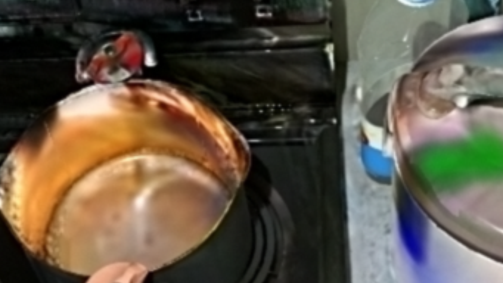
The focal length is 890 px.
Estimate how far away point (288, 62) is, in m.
1.00
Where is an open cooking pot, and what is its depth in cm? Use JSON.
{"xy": [168, 230], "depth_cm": 92.7}
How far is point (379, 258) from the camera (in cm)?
95.0
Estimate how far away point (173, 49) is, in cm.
100.8
